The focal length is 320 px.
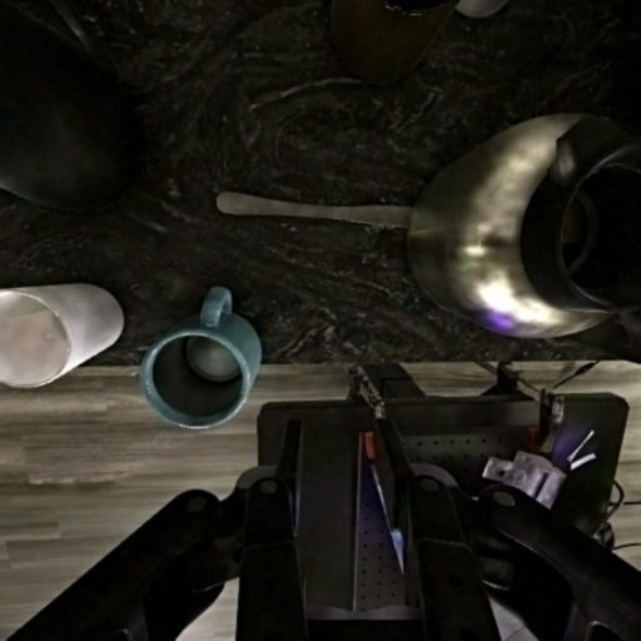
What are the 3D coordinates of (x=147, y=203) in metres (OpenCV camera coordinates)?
(-0.160, -0.108, 0.294)

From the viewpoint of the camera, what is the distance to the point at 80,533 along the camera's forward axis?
134.2 centimetres

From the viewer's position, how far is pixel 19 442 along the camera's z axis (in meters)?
1.242

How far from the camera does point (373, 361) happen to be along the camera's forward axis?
0.343 meters

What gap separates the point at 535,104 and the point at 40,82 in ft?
1.291

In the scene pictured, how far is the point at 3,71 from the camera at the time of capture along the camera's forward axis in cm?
17.3

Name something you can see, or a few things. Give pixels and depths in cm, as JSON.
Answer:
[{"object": "silver butter knife", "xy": [266, 207], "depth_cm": 29.9}, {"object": "teal mug", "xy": [219, 351], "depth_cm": 32.1}, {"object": "white mug", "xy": [51, 341], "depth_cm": 29.2}]

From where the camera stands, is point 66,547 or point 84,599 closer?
point 84,599

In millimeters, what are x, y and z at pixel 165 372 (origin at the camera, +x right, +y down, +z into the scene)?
(-133, 45, 273)

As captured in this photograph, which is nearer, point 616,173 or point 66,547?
point 616,173

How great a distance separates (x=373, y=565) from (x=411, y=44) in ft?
2.181

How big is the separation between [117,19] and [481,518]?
410 millimetres

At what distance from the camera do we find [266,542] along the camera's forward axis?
73mm

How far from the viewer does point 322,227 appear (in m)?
0.311

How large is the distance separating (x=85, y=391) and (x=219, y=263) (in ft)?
4.121

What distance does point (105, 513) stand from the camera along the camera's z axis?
133.2cm

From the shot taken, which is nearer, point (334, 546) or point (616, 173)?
point (616, 173)

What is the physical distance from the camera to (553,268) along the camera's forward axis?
18.3 centimetres
